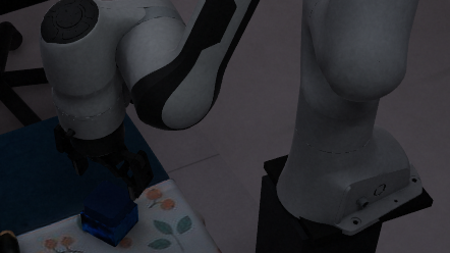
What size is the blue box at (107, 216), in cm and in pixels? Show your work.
Real size ≈ 8.5 cm
Opposite edges: (96, 237), (122, 188)
Apparent size = √((122 - 96)² + (237 - 188)²) = 55 px
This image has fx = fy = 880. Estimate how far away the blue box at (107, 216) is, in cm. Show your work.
Distance from the camera = focal length × real size / apparent size = 880 × 8.5 / 55 = 136.0 cm
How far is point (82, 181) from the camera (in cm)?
141.8
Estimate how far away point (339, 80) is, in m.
1.057
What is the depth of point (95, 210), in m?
1.292
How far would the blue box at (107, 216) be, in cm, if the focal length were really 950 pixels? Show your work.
Distance from the camera = focal length × real size / apparent size = 950 × 8.5 / 55 = 146.8 cm
